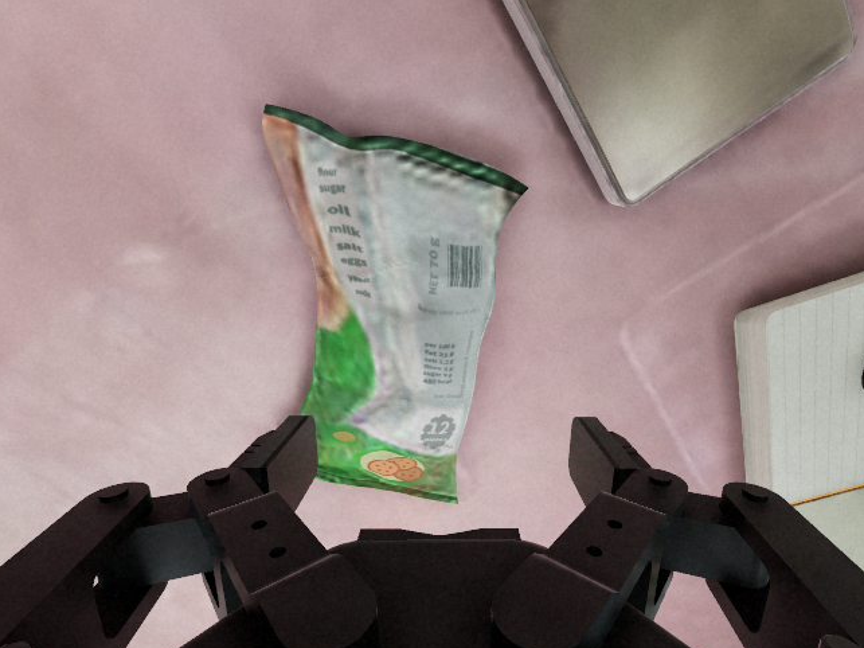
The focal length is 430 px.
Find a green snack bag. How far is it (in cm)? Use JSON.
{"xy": [376, 239], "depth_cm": 19.0}
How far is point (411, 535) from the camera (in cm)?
8.2
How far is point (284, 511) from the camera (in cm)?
7.7
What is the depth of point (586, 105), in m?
0.18
